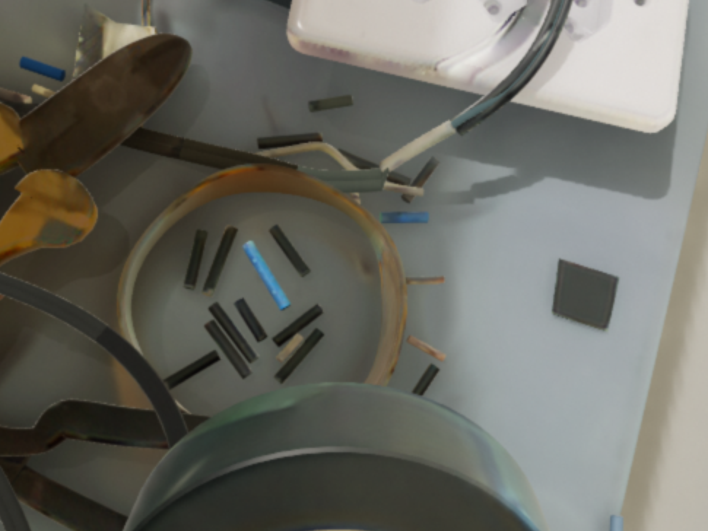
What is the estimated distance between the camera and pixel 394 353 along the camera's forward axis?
0.218 m

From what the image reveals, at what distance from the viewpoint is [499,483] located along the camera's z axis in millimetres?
93

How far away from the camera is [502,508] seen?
0.090 meters

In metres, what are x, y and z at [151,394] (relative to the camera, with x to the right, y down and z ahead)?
(-0.047, 0.030, 0.178)

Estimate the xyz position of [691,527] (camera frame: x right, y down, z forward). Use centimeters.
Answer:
(25.7, 19.9, 55.6)

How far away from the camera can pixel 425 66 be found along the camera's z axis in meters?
0.215

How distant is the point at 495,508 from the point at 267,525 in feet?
0.091

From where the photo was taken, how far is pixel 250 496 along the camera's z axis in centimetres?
9.0

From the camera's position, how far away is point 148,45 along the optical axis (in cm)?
22.8

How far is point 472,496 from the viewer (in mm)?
90

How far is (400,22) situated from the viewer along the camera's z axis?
0.707 feet
